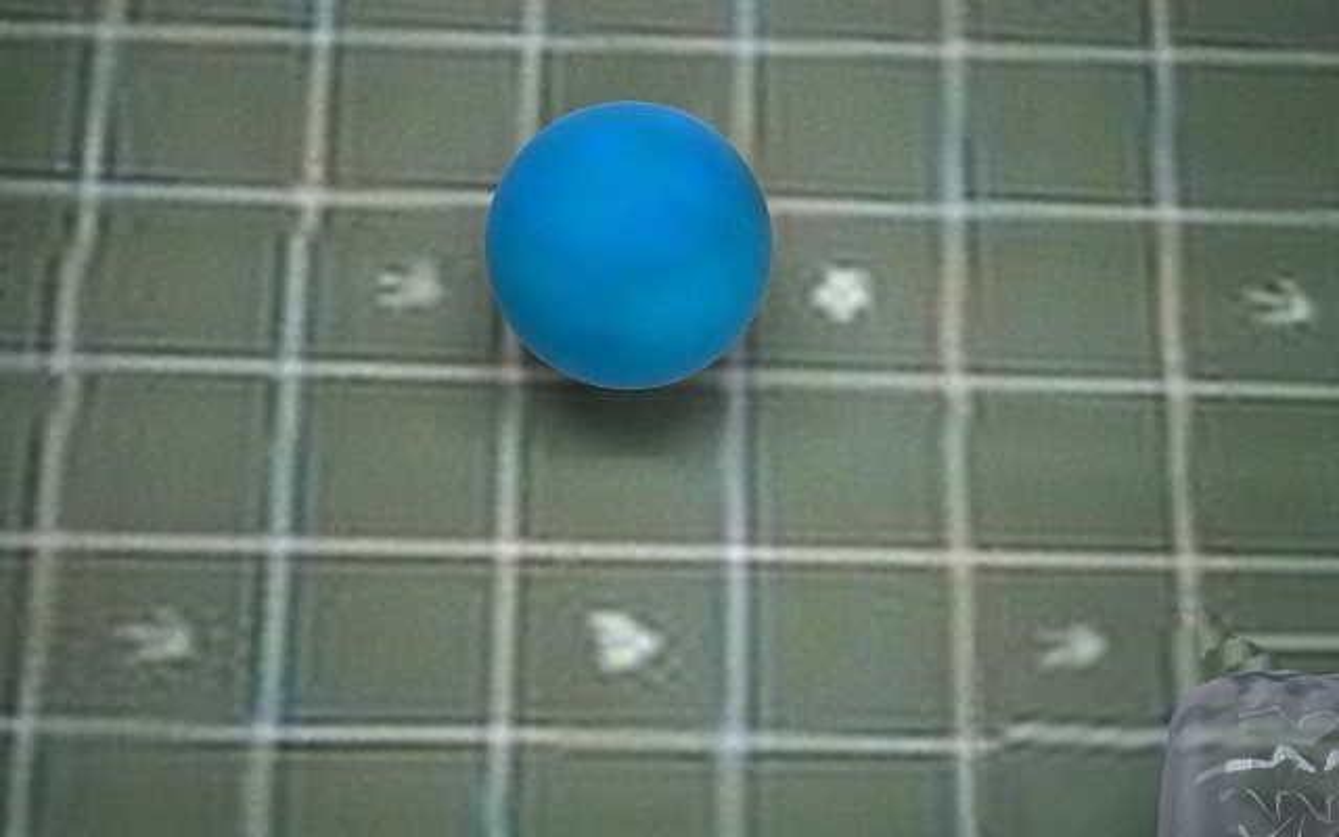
Query: Let's figure out how wide the blue ball is.
A: 63 mm B: 119 mm C: 228 mm
Result: A
